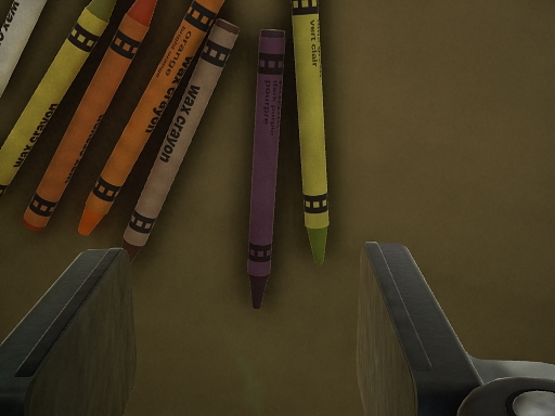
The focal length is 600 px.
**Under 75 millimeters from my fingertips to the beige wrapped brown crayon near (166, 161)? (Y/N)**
N.

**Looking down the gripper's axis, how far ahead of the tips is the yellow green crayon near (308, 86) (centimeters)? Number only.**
10.2

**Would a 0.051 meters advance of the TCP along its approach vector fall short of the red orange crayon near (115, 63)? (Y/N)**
Y.

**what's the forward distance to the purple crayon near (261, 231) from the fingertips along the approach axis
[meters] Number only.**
0.105

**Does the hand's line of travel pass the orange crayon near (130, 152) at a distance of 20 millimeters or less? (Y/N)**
N.

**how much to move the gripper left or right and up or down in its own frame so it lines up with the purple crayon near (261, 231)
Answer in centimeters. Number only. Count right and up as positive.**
[-0.1, -2.3]

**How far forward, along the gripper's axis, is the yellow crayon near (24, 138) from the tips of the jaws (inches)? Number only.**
4.3

